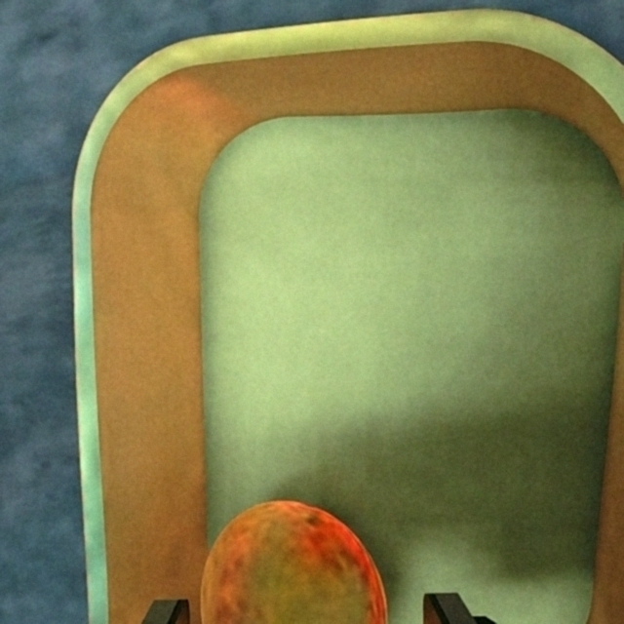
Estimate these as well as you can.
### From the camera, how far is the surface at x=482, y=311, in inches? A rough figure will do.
around 7 in

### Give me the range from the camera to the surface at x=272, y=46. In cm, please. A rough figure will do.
around 13 cm

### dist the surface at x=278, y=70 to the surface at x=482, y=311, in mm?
around 78 mm

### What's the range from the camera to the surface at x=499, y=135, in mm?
around 167 mm

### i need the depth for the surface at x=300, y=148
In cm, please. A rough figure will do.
around 18 cm

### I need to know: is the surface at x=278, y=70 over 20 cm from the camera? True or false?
false

